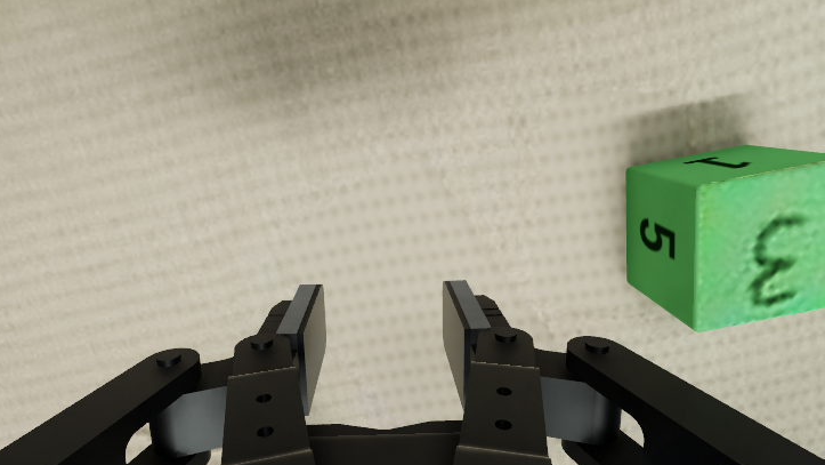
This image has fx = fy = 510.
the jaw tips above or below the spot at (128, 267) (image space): below
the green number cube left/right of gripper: right
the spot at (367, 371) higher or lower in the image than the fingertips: lower
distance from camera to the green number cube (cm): 21.4
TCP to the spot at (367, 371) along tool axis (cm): 12.9
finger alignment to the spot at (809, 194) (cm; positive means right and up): [+17.9, +2.6]
